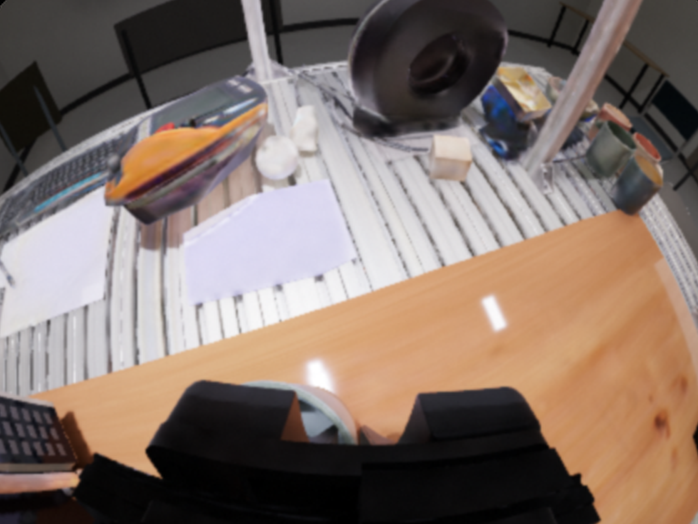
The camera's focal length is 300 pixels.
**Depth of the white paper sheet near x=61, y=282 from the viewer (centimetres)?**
29.9cm

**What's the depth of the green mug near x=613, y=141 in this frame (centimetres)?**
36.3cm

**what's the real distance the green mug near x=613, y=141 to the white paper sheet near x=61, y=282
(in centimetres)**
92.2cm

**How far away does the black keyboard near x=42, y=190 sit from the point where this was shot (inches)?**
14.3in

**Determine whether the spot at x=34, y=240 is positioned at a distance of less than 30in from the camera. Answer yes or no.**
yes

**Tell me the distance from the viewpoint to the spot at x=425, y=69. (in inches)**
16.2in

